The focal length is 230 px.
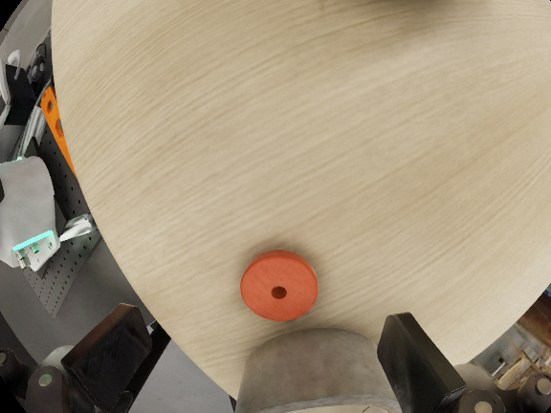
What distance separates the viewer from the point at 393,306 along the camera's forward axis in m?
0.112

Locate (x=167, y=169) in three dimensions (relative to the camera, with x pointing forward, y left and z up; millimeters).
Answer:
(103, 53, 18)

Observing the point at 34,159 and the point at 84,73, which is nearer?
the point at 84,73

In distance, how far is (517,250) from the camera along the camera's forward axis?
10.1cm

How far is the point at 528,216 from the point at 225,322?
0.745 feet

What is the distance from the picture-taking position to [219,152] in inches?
3.96

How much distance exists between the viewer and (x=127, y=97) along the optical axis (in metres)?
0.097

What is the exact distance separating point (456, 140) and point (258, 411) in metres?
0.165

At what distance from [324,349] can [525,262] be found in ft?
0.597

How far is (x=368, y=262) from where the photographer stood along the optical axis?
10.7 cm

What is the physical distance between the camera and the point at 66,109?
0.099 meters

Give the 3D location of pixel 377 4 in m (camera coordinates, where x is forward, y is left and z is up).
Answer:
(0.080, -0.053, 0.108)

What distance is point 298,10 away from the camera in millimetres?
84

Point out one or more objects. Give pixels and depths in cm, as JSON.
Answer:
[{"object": "orange ring", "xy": [274, 303], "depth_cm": 10.3}]

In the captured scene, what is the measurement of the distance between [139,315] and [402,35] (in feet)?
0.563

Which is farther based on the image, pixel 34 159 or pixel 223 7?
pixel 34 159

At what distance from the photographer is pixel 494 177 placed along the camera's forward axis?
0.307 ft
